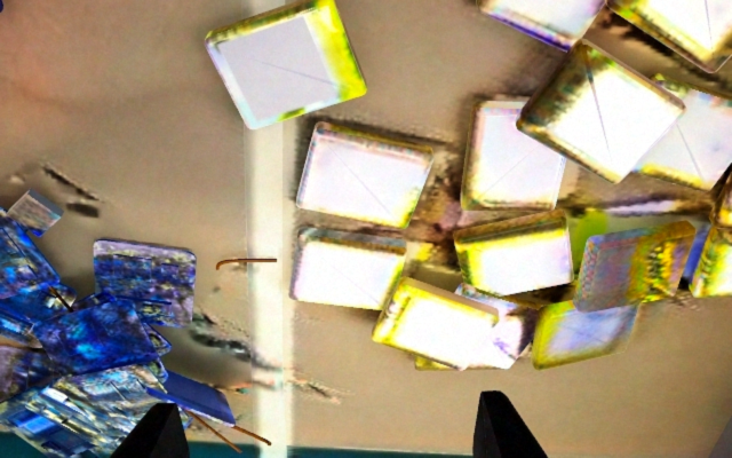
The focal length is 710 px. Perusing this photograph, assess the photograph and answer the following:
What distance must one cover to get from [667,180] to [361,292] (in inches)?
3.62

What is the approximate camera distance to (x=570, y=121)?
0.569 feet

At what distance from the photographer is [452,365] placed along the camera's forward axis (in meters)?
0.224

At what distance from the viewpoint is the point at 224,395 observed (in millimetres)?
247

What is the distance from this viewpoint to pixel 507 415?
0.094m

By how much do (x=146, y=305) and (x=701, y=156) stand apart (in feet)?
0.544

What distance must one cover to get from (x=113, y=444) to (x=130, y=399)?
1.47 inches

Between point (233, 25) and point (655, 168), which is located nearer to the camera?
point (233, 25)

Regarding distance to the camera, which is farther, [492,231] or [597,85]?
[492,231]

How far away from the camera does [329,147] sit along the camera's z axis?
184 mm

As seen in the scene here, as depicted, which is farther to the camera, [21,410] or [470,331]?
[21,410]

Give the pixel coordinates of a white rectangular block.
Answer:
(368,194)

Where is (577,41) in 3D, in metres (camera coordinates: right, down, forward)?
(0.049, -0.044, 0.165)

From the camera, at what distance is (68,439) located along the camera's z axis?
24.7 cm

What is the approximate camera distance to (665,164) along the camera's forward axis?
188mm

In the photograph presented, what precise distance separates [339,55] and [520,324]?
0.345ft

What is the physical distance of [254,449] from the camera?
0.278 metres

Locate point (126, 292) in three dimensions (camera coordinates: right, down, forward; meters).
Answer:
(-0.074, 0.020, 0.220)
